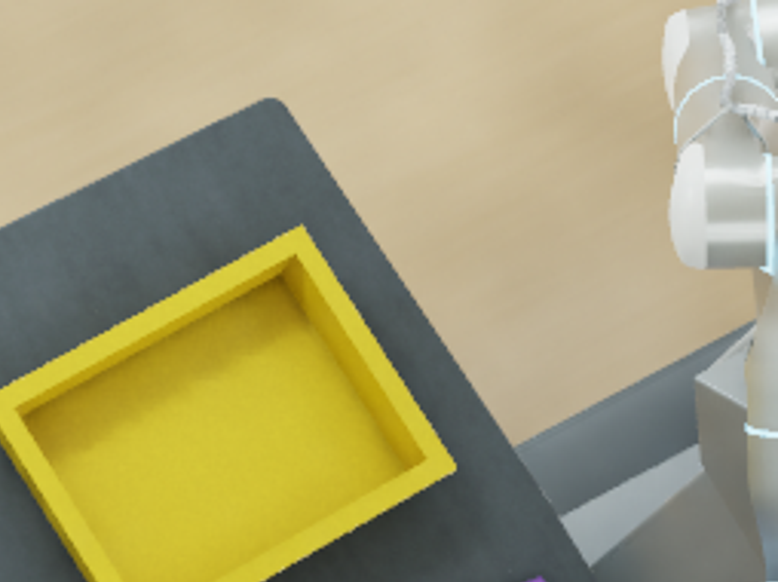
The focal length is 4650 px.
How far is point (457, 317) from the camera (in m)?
5.51
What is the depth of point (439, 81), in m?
5.59
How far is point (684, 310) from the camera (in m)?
5.57
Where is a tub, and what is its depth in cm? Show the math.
Position in the image: (212, 445)
Opposite edges: (145, 310), (290, 563)
Size in the image = √((290 − 145)² + (563 − 310)²) = 292 px
True size ≈ 28.6 cm
Distance from the camera = focal length × true size ÷ size in the image = 4650 × 28.6 ÷ 292 = 455.4 cm
